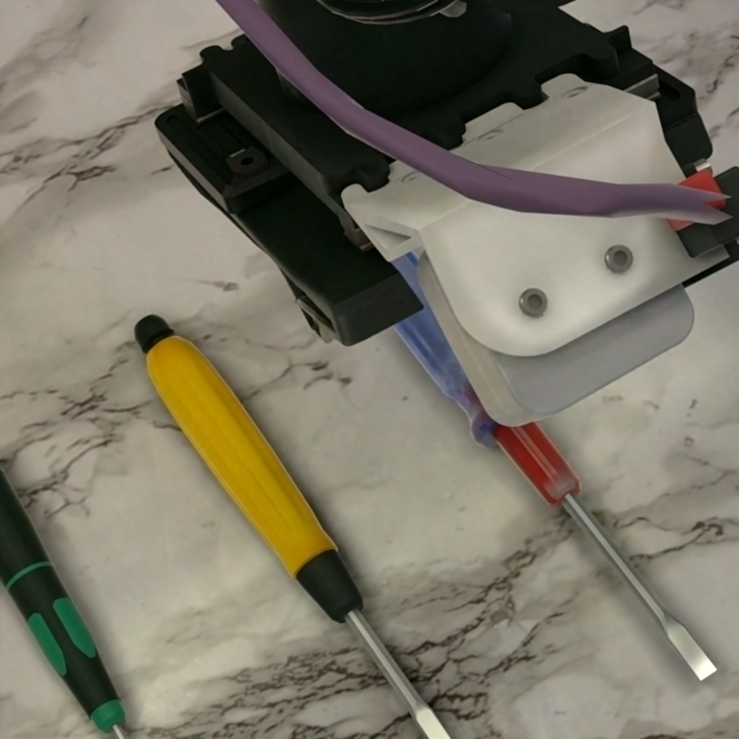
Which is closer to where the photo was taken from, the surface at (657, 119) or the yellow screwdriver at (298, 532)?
The surface at (657, 119).
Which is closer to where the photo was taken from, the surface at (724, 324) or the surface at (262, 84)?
The surface at (262, 84).
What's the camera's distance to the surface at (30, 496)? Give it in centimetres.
56.3 centimetres.
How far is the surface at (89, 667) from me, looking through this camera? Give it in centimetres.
52.1 centimetres.
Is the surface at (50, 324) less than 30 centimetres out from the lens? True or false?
False.
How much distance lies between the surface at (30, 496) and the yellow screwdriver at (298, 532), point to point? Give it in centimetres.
9.1 centimetres.
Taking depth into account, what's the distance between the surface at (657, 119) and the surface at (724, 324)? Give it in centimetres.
24.5 centimetres.
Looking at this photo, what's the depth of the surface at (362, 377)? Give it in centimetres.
58.0 centimetres.
